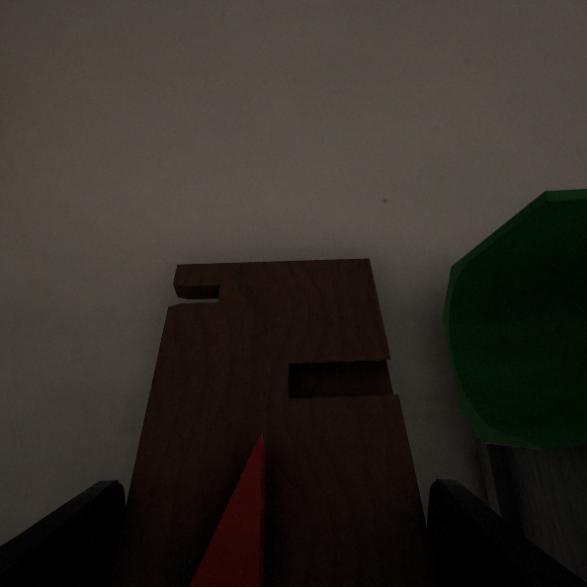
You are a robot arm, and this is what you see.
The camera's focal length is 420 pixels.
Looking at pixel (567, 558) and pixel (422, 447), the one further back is pixel (422, 447).
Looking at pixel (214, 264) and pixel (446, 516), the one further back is pixel (214, 264).
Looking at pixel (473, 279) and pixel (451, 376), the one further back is pixel (451, 376).
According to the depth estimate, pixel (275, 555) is 0.088 m from the camera.
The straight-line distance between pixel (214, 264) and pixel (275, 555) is 0.092 m.
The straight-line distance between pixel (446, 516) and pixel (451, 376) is 0.116 m.
